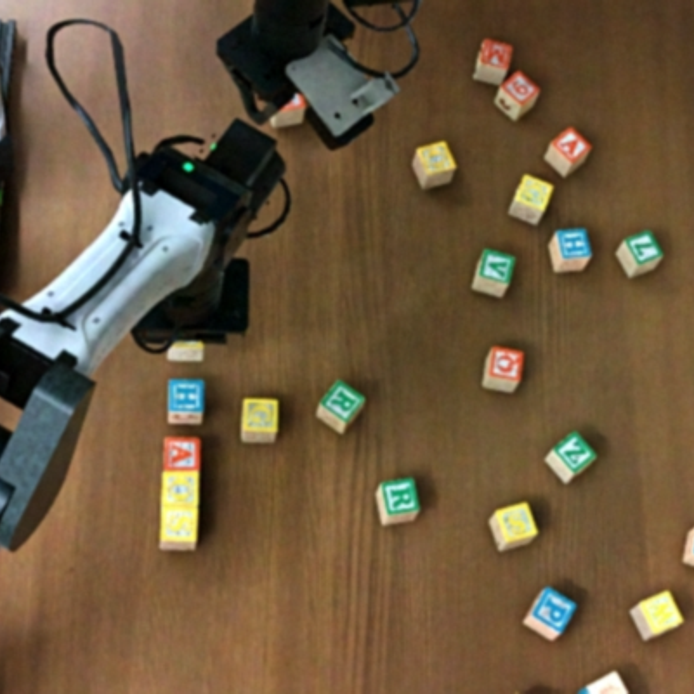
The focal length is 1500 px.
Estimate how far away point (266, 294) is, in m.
1.385
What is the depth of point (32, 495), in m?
0.881
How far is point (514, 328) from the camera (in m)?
1.416
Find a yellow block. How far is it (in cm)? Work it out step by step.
Pixel: (649, 620)
Edges: (636, 625), (676, 605)
Size in the image = sqrt((676 - 636)**2 + (625 - 605)**2) = 45 px
Physical size ~ 4.0 cm
Depth = focal length * physical size / size in the image = 1500 * 4.0 / 45 = 133.3 cm
